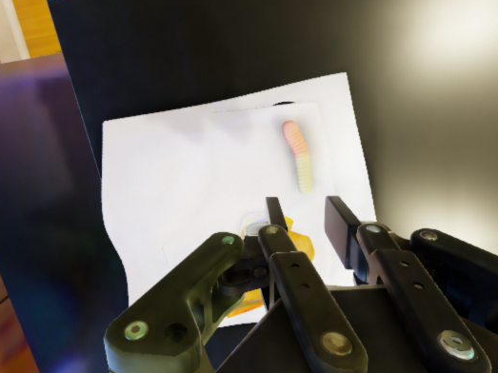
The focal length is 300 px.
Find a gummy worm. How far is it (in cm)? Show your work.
Position in the image: (300, 157)
Edges: (289, 120), (310, 193)
Size in the image = sqrt((310 - 289)**2 + (193 - 120)**2) = 76 px
Real size ~ 5.5 cm
Distance = focal length * real size / size in the image = 300 * 5.5 / 76 = 21.7 cm
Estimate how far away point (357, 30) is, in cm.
19.6
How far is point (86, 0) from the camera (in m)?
0.20
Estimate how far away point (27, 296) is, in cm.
61.6
